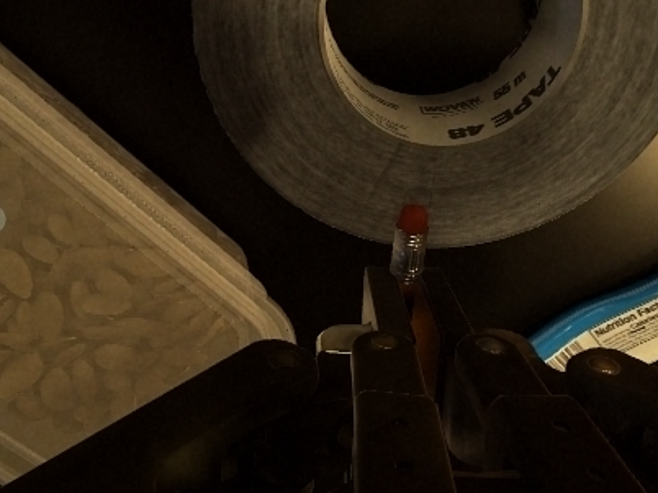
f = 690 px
The distance between the camera and the pencil @ x=413, y=254 comes out to 0.16 metres.
Weighing pixel x=594, y=161 against pixel x=562, y=438 for camera distance, the nearer is pixel x=562, y=438.
The difference in camera distance, pixel x=5, y=45 minus the tape roll @ x=283, y=63, is 0.05 metres.
Pixel x=465, y=143 lies at roughly 0.22 metres from the camera.
Straight-line distance, the tape roll @ x=283, y=63 to pixel x=531, y=79: 0.08 metres.
The range from the camera to pixel x=421, y=12 is 0.25 metres.
Pixel x=531, y=79 lies at roughly 0.23 metres from the camera.
Looking through the camera, pixel x=583, y=479 is about 0.09 metres away.
